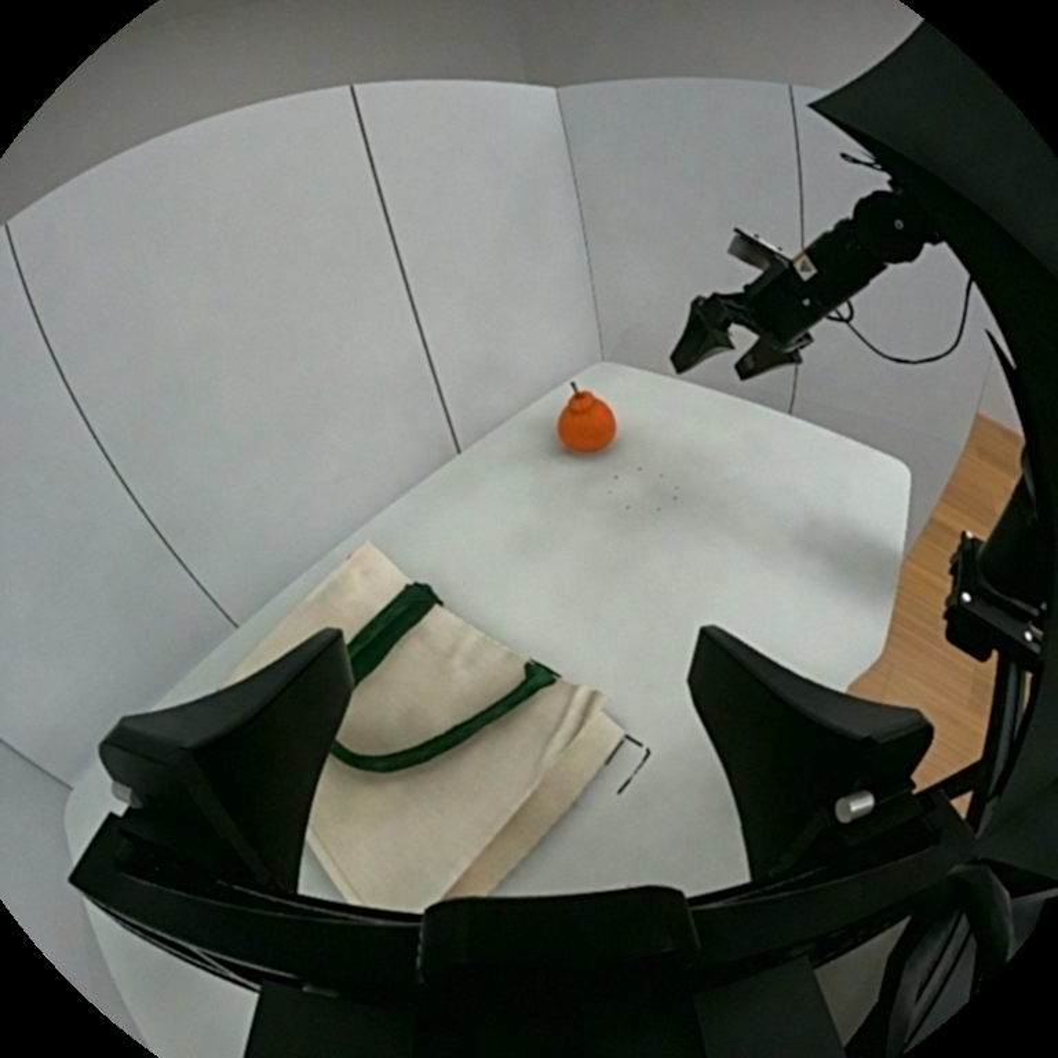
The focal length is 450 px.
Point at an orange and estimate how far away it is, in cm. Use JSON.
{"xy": [587, 423], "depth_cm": 56.0}
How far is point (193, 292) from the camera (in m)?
0.311
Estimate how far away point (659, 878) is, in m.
0.244
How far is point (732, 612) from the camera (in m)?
0.397
